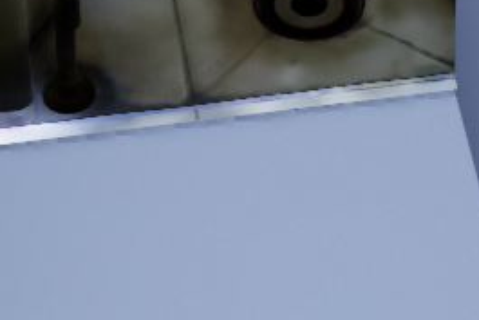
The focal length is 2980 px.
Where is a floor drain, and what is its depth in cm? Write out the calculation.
Location: (313, 18)
Edge pixels: (253, 3), (364, 3)
Apparent size = 364 - 253 = 111 px
Physical size: about 11.9 cm
Distance = focal length * physical size / apparent size = 2980 * 11.9 / 111 = 319.5 cm
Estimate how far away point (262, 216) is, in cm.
295.9
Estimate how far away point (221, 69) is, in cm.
308.8
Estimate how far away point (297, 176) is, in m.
3.000
